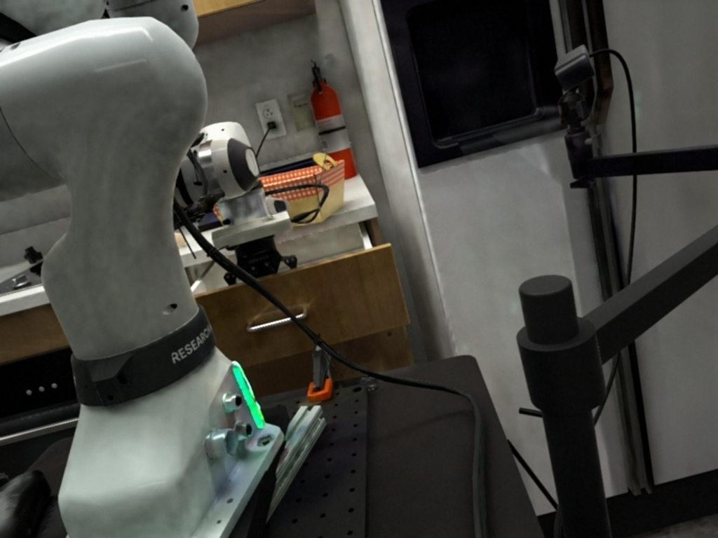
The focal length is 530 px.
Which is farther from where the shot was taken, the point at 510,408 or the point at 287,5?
the point at 287,5

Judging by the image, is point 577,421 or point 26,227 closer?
point 577,421

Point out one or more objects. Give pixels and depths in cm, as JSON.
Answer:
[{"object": "fire extinguisher", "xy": [329, 135], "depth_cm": 159.4}]

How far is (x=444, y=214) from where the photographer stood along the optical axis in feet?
3.23

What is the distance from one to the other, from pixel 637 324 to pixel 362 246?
113.3 centimetres

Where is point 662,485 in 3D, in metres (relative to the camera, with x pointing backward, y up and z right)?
(-1.189, -0.488, 0.682)

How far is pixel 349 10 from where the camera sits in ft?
4.46

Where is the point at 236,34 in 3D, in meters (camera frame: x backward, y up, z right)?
(-1.593, 0.707, -0.369)

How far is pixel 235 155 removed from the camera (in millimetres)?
822

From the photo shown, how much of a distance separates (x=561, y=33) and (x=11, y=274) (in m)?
1.54

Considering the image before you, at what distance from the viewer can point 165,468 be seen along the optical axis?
15.46 inches

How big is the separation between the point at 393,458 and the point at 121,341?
0.28 m

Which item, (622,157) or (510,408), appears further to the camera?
(510,408)

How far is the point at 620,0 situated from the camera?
2.968ft

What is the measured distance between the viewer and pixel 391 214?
70.10 inches

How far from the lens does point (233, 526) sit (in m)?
0.41

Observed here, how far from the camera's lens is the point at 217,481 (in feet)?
1.43

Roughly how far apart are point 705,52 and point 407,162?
0.55 metres
